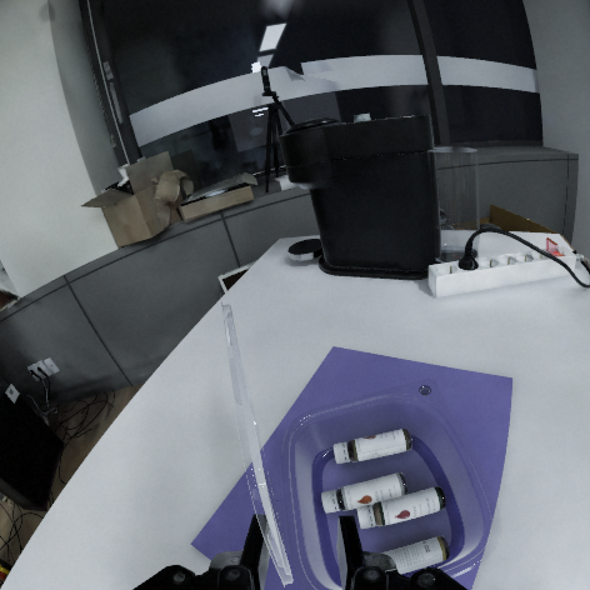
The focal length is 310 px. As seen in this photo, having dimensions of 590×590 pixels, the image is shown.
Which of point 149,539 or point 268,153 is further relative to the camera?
point 268,153

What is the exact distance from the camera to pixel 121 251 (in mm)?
1319

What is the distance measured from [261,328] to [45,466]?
1656 mm

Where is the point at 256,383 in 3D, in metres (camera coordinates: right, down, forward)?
(-0.055, 0.125, 0.427)

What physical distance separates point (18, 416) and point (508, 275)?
80.38 inches

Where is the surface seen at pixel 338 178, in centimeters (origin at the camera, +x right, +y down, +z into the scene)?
(7.7, -21.4, 53.5)

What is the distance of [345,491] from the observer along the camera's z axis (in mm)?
234

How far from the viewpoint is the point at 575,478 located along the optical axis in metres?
0.176

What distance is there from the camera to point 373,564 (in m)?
0.081

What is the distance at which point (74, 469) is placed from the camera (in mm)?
1172

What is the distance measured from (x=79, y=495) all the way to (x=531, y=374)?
2.091 ft

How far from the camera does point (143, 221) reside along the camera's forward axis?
1.189m

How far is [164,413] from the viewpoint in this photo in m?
0.413

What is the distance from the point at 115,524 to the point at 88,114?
5.592ft

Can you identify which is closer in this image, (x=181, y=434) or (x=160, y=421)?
(x=181, y=434)

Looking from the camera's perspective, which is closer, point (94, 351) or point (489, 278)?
point (489, 278)

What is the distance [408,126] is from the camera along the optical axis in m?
0.424
